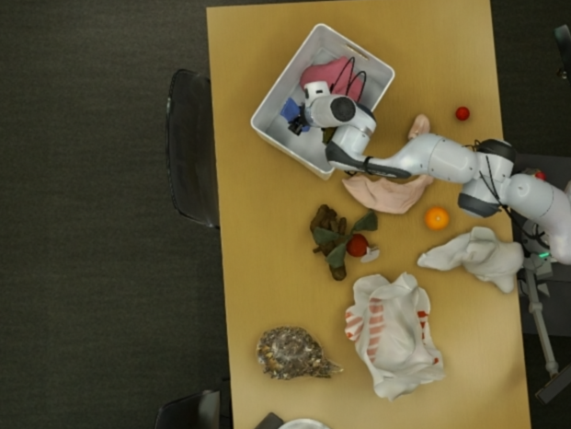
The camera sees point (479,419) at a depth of 2.36 meters.
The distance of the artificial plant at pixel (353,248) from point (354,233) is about 0.09 meters.
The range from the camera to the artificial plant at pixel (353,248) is 2.37 meters.
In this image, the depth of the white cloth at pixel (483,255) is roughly 2.34 meters.
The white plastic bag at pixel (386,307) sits 2.40 meters from the camera.
